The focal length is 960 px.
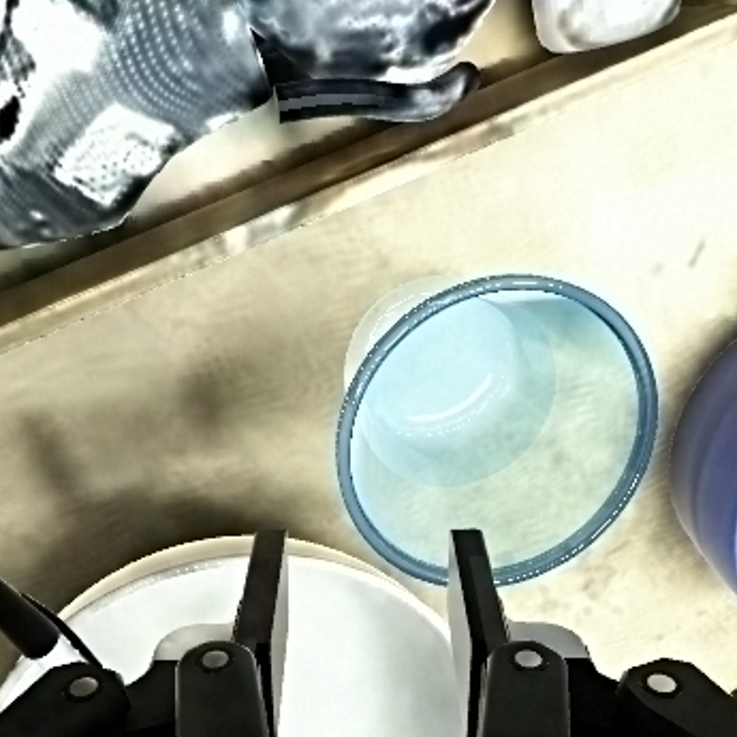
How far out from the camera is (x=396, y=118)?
0.218m

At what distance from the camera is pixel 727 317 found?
30.3 centimetres

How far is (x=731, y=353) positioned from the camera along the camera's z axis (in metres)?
0.299

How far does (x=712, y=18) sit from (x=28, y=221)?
0.547 ft

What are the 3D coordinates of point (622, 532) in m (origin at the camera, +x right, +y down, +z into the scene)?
(0.085, 0.056, 0.322)

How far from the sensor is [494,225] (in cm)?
27.6

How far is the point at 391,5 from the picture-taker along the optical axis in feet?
0.701

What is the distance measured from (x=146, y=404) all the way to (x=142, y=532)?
41 millimetres

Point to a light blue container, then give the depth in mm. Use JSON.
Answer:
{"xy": [554, 387], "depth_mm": 266}

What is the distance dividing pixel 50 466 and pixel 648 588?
20.3 centimetres

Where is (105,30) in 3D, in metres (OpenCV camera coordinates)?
(-0.054, -0.069, 0.201)

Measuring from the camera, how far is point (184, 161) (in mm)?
248

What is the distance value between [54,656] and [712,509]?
0.187 m

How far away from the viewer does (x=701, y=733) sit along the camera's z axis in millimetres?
125

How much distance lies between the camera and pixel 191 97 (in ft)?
0.674
